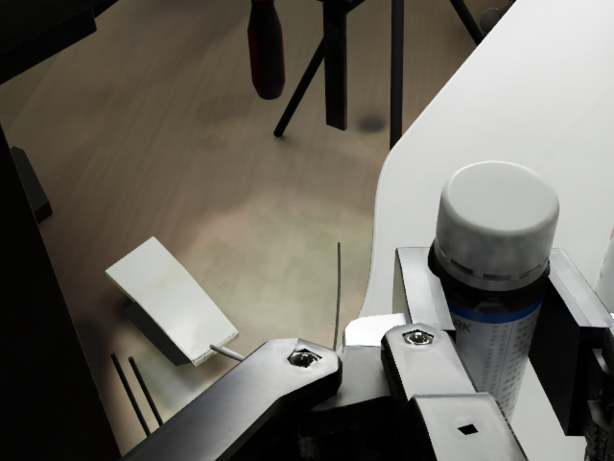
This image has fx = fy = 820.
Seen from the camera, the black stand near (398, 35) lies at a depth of 105.1 centimeters.
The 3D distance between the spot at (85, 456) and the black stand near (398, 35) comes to 64.6 centimeters.
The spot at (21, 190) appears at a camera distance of 50.0 centimeters.
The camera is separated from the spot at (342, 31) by 55.5 centimeters.
